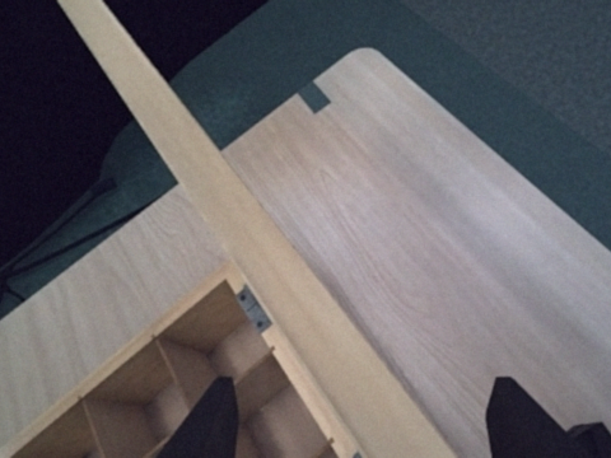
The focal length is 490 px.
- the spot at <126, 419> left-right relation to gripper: left
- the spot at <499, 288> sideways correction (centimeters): right by 12
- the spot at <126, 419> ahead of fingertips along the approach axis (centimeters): 17
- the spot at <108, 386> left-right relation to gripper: left
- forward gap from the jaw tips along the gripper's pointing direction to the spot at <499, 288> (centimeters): 21
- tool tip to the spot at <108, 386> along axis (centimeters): 17
